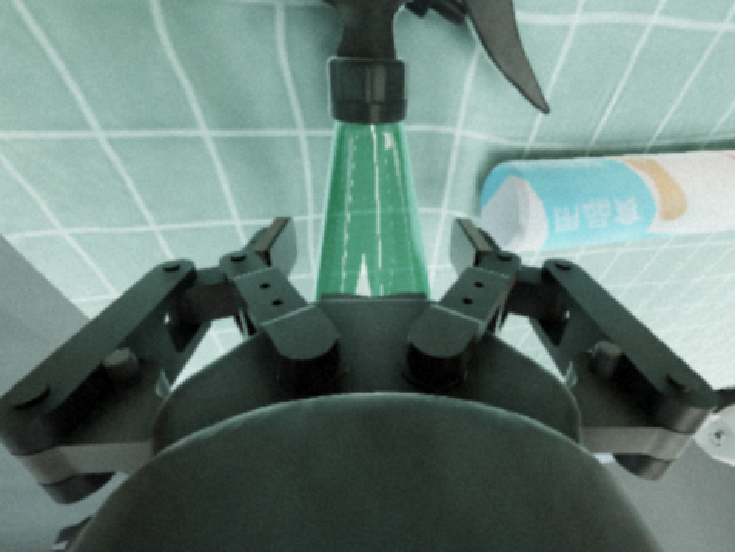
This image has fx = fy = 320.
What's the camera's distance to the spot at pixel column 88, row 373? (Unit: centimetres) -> Roughly 7.0 cm
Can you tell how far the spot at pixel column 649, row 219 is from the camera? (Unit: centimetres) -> Roughly 14.1 cm
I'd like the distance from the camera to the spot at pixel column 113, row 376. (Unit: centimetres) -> Roughly 7.4 cm
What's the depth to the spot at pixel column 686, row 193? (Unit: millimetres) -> Roughly 138 mm
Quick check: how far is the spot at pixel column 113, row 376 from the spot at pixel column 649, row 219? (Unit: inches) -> Roughly 8.2 in
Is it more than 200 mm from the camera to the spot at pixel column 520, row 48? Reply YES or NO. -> NO
